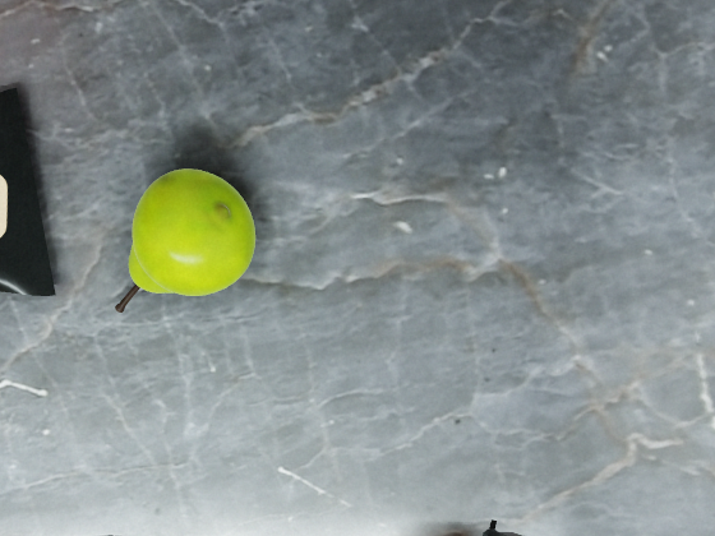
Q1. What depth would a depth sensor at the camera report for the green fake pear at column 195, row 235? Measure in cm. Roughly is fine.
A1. 16

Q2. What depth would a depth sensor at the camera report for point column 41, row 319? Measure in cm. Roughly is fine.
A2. 19

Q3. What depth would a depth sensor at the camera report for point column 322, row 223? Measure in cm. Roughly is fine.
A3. 19

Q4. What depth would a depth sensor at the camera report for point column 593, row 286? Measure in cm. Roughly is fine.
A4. 20

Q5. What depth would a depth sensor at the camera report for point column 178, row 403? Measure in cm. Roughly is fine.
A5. 19

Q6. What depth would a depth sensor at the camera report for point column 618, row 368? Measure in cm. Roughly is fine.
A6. 21

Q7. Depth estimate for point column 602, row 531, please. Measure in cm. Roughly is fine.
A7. 21

